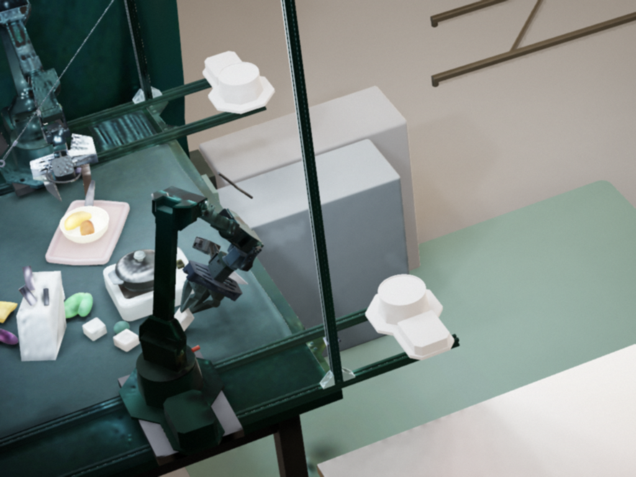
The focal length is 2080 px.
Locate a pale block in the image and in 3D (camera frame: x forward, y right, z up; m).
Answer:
[130, 338], at (4.469, -0.402, -0.215)

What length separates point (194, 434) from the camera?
4147 mm

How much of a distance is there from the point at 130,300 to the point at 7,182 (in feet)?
1.97

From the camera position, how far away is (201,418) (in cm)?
416.3

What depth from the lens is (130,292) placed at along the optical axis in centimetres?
455.8

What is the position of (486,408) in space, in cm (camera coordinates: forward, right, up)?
(427.3, 34.6, -34.8)

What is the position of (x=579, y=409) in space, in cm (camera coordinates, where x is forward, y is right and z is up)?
(424.2, 53.3, -34.8)

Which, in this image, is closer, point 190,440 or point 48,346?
point 190,440

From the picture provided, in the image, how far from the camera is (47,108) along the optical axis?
4.64m

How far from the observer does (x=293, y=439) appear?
4.37 meters

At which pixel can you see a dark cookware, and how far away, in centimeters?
[141, 268], 453.8 centimeters

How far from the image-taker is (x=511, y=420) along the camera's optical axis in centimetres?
423.7

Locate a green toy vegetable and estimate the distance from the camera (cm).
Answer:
(73, 302), 457.0 cm

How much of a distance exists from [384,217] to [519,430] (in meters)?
1.23

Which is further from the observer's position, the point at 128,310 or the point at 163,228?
the point at 128,310

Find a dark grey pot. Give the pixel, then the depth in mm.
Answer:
(148, 287), 4536 mm

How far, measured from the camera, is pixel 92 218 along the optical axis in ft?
15.85

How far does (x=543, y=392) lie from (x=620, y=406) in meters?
0.16

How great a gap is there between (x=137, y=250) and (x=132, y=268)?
0.08m

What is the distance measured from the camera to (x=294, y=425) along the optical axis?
4348 mm

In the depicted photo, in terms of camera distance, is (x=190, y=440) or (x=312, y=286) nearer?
(x=190, y=440)

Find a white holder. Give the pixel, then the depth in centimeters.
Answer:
(40, 345), 447.8 centimeters
